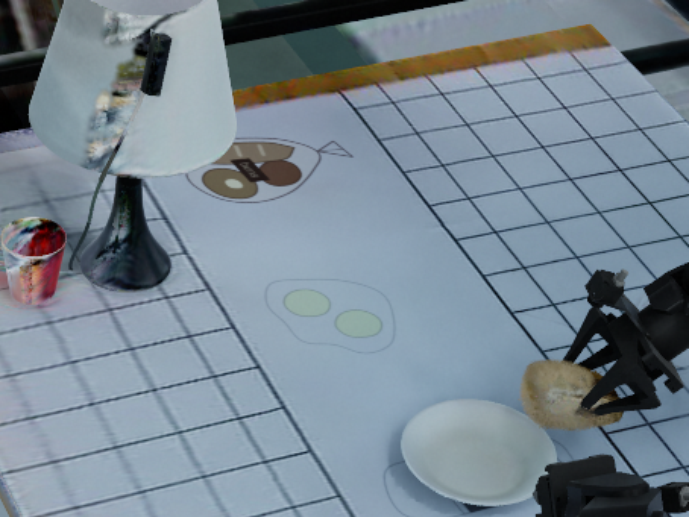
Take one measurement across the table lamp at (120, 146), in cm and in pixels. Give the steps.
Physical size ≈ 19.2 cm
Edge pixels: (45, 146), (230, 146)
Size in the image = 230 - 45 = 185 px
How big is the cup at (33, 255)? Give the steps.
Physical size ≈ 9.5 cm
Edge pixels: (33, 217), (33, 304)
Size in the image = 304 - 217 = 87 px
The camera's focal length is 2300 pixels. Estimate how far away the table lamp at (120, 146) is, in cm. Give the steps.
Depth = focal length × physical size / size in the image = 2300 × 19.2 / 185 = 238.7 cm
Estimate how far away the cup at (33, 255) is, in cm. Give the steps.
Depth = focal length × physical size / size in the image = 2300 × 9.5 / 87 = 251.1 cm
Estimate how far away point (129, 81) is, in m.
2.298
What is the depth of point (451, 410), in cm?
236.5
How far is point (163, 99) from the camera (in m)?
2.311
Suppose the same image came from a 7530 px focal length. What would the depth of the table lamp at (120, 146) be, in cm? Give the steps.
Depth = focal length × physical size / size in the image = 7530 × 19.2 / 185 = 781.5 cm
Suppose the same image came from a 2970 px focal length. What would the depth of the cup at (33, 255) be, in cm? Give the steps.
Depth = focal length × physical size / size in the image = 2970 × 9.5 / 87 = 324.3 cm
